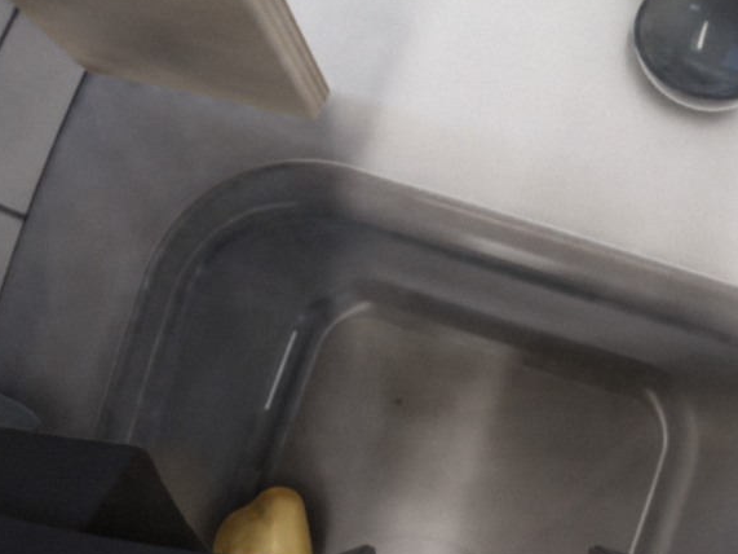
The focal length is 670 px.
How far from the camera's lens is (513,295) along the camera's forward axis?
0.542 ft

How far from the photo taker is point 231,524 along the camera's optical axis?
0.617 ft

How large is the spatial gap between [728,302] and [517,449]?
87 mm

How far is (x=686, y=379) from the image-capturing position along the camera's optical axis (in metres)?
0.18

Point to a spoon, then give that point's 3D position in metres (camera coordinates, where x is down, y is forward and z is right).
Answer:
[728,31], at (-0.062, 0.143, 0.089)

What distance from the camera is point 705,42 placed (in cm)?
14.7

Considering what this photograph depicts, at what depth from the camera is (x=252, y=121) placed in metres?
0.17

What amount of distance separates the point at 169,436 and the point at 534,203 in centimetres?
10.7

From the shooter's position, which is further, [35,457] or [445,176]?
[445,176]

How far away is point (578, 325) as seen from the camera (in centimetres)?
17.2

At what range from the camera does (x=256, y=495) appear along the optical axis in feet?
0.69

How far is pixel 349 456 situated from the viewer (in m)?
0.21

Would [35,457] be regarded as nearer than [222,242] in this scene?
Yes

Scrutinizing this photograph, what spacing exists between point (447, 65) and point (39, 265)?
0.395 feet

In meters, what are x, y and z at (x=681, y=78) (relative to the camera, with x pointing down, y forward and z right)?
(-0.049, 0.147, 0.076)

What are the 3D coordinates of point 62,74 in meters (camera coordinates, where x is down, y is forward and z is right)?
(-0.054, 0.166, -0.085)

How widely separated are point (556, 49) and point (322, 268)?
89 mm
